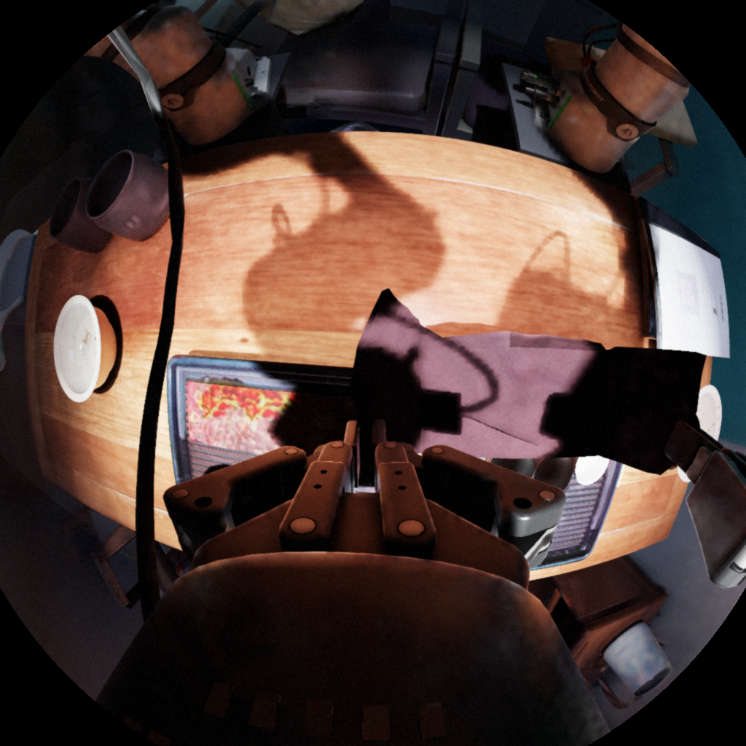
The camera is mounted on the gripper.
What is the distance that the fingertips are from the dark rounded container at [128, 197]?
42.6 centimetres.

